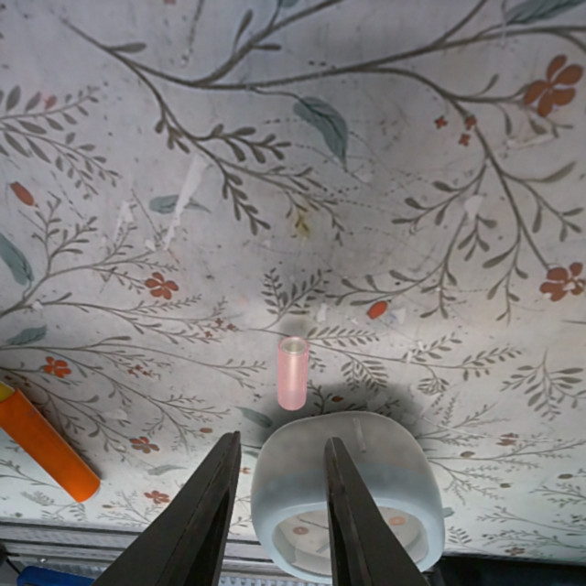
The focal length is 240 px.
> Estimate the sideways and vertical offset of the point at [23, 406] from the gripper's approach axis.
Left by 154 mm, down by 27 mm.
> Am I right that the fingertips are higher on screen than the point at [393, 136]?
No.
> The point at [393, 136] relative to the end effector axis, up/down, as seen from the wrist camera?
Up by 107 mm.
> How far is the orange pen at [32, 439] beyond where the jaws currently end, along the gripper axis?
~34 mm.
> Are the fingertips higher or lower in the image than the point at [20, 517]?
Higher.
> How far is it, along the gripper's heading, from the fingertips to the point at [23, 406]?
~39 mm.
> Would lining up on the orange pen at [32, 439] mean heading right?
No.
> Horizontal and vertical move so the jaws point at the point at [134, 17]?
Left by 47 mm, up by 139 mm.
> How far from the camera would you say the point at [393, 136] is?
~87 mm.
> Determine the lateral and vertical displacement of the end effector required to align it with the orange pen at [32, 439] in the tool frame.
Left by 152 mm, down by 47 mm.
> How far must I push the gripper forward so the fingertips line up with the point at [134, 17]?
~40 mm.
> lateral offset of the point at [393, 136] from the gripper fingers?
Right by 38 mm.
